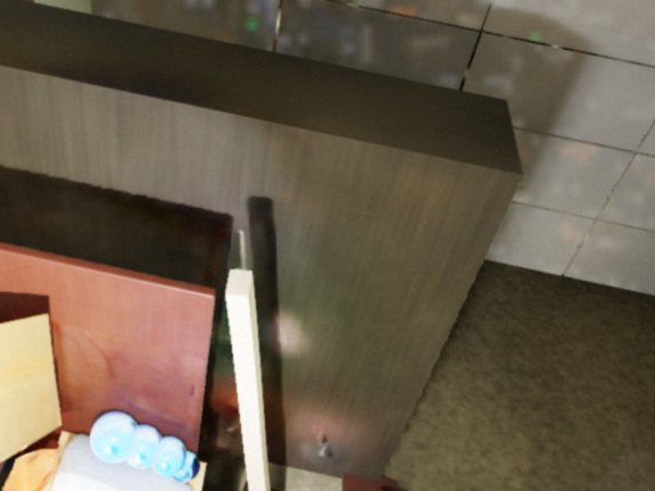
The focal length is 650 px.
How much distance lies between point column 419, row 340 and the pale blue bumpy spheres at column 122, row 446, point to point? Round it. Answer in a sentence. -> Point column 419, row 340 and the pale blue bumpy spheres at column 122, row 446 sit about 1.2 metres from each other.
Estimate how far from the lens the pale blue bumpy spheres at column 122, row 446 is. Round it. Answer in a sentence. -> In camera coordinates, the pale blue bumpy spheres at column 122, row 446 have a depth of 2.0 metres.
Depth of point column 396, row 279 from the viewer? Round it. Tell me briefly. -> The depth of point column 396, row 279 is 2.4 metres.
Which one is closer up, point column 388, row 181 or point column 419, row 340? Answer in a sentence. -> Looking at point column 388, row 181 and point column 419, row 340, the camera sits closer to point column 388, row 181.
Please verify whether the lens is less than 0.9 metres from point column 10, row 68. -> no
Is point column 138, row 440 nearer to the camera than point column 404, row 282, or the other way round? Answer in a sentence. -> Of point column 404, row 282 and point column 138, row 440, the lower depth value goes to point column 138, row 440.
